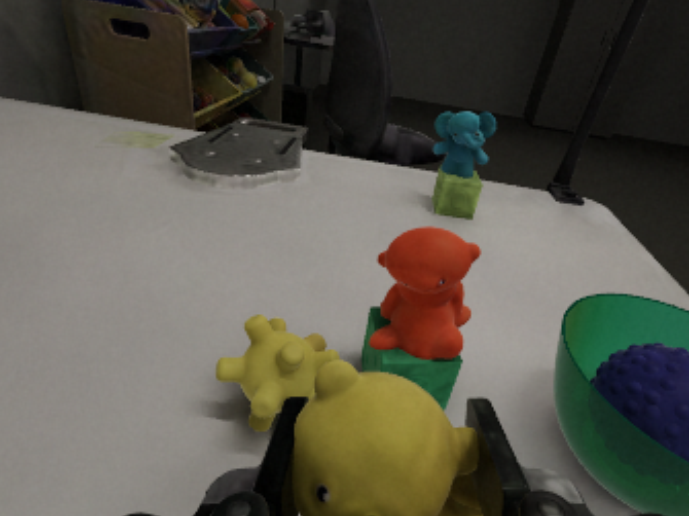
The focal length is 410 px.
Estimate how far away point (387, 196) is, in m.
0.61
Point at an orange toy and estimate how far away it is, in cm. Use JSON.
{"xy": [434, 284], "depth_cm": 23.7}
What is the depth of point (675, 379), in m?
0.24
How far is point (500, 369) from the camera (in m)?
0.34
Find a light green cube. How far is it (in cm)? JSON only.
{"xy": [459, 190], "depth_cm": 55.6}
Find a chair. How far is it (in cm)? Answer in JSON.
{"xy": [352, 77], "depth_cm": 152.2}
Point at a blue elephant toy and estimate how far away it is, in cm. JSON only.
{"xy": [457, 146], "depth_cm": 54.5}
